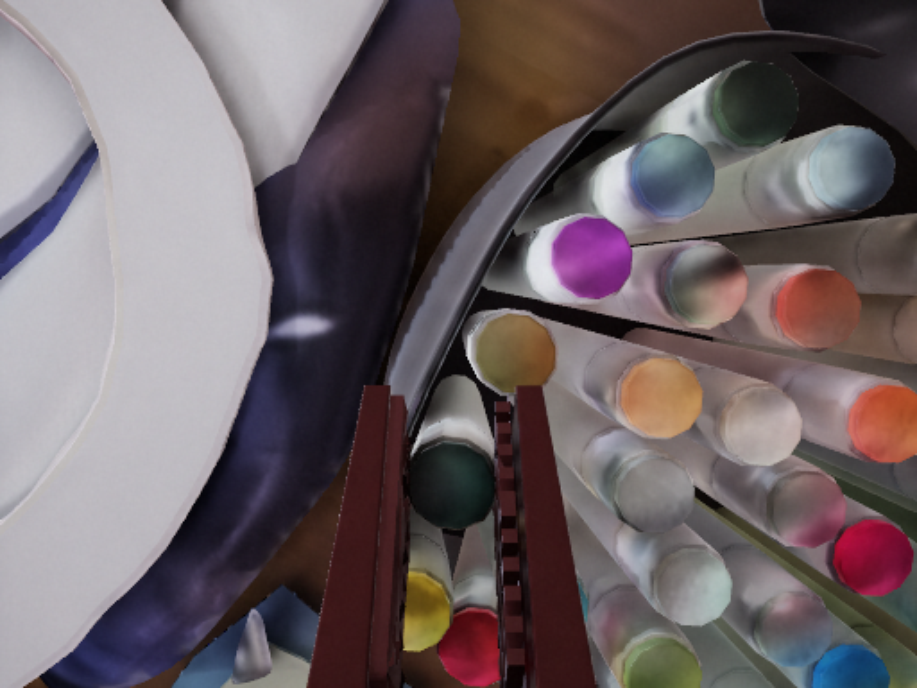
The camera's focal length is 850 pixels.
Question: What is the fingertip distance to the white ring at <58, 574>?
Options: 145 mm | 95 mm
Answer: 145 mm

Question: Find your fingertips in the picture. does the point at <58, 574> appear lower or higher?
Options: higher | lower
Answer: lower

